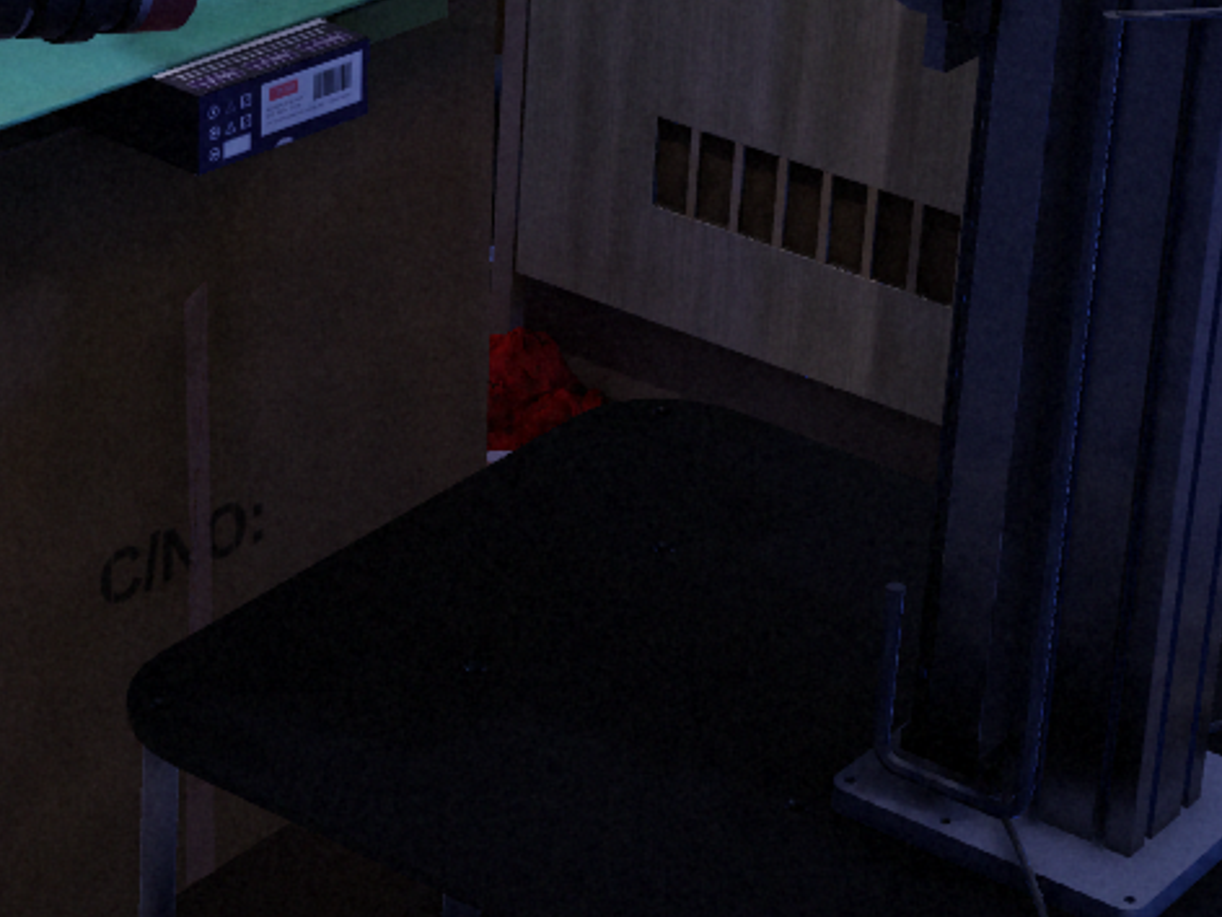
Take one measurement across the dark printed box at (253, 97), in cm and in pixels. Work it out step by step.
True size ≈ 15.5 cm
Edges: (122, 144), (370, 57)
Size in the image = sqrt((370 - 122)^2 + (144 - 57)^2) = 263 px
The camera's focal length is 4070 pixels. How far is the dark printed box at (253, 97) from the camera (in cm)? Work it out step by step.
Distance = focal length * true size / size in the image = 4070 * 15.5 / 263 = 239.9 cm
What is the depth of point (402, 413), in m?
2.648
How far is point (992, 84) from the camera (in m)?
2.028
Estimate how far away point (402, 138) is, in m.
2.579
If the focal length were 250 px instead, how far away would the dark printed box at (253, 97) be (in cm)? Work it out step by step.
Distance = focal length * true size / size in the image = 250 * 15.5 / 263 = 14.7 cm
